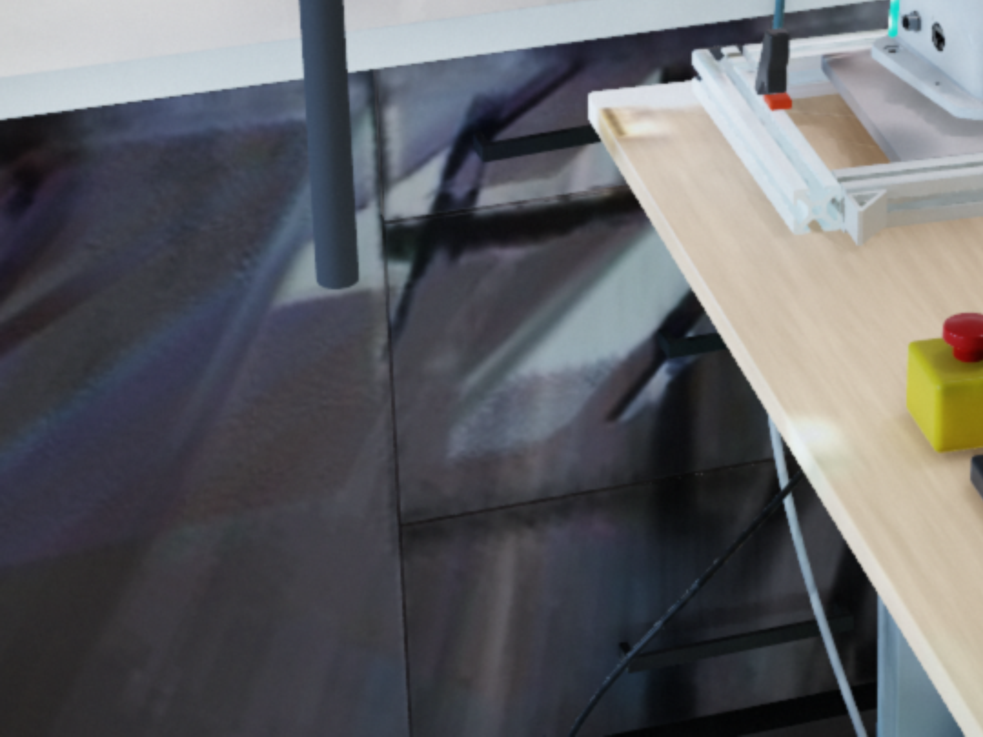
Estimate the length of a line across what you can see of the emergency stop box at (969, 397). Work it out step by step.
Actual span ≈ 9.3 cm
Edge pixels: (969, 313), (969, 449)
Span in the image = 449 - 313 = 136 px
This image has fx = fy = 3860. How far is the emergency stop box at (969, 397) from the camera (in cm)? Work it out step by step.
Depth = focal length · actual span / span in the image = 3860 · 9.3 / 136 = 264.0 cm
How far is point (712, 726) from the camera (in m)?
3.899
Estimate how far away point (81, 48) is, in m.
3.298
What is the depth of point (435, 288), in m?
3.482
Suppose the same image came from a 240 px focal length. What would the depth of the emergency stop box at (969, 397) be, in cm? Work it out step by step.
Depth = focal length · actual span / span in the image = 240 · 9.3 / 136 = 16.4 cm
